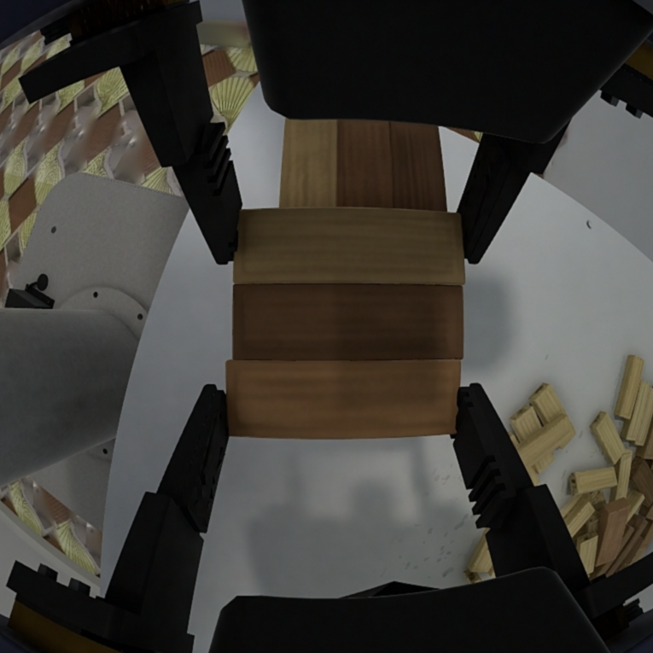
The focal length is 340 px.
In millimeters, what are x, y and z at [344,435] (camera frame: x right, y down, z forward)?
(5, 30, 89)

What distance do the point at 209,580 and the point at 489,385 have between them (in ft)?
0.82

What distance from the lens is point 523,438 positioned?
0.619ft

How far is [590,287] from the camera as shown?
0.20 m

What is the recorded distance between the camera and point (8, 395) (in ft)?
0.56

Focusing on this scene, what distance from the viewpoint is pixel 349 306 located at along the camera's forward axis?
0.09 metres

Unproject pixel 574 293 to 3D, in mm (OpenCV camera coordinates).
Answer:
(182, -25, 200)

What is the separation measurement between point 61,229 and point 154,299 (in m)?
0.40

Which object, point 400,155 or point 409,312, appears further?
point 400,155

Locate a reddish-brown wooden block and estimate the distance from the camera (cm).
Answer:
(400, 407), 8.9 cm

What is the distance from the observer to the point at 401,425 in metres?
0.09

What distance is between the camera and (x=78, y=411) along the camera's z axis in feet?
0.83

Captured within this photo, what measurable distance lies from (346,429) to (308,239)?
5.3 cm

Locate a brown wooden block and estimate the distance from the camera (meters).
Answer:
[432,335], 0.092 meters

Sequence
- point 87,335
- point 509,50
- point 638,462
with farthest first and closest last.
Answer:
point 87,335 > point 638,462 > point 509,50

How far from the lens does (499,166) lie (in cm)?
6.5

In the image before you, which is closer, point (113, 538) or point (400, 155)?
point (400, 155)

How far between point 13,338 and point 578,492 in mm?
464

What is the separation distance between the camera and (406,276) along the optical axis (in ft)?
0.30
